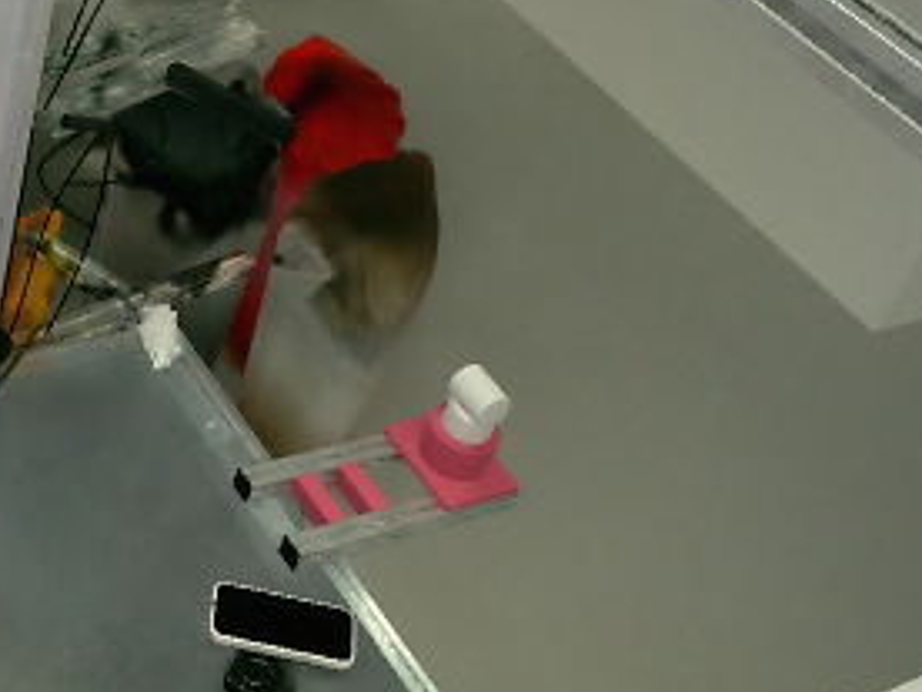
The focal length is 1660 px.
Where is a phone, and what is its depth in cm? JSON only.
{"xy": [242, 613], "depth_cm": 169.3}
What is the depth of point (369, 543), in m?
1.85
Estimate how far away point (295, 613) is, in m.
1.71
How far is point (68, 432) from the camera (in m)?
1.88
